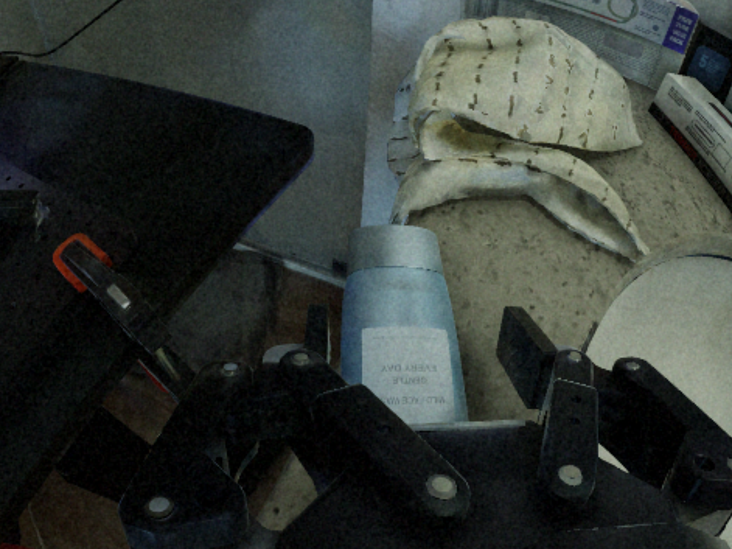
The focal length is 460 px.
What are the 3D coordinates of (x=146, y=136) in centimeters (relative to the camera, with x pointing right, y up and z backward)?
(-18.3, 12.0, -34.8)

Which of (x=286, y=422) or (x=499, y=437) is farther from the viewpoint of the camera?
(x=286, y=422)

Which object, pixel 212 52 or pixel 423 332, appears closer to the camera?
pixel 423 332

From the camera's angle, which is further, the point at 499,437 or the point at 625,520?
the point at 499,437

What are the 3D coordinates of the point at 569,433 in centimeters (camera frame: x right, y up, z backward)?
(4.4, -3.3, -8.7)

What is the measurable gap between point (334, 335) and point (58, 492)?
2.684 ft

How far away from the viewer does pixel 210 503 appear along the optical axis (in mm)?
75

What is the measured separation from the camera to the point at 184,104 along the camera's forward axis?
0.376 meters

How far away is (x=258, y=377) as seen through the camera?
11.9cm

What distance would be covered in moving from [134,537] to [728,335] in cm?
41.9

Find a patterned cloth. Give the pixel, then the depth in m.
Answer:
(585, 104), 0.260 m

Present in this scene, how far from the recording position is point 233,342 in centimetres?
112.0

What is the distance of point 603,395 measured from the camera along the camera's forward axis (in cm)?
12.0

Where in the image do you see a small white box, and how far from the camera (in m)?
[715,153], 0.278 m

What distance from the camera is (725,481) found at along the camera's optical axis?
2.89 inches

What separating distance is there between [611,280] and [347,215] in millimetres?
858

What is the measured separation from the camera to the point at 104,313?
243 mm

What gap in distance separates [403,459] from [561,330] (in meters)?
0.151

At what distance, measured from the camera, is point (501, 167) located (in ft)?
0.768
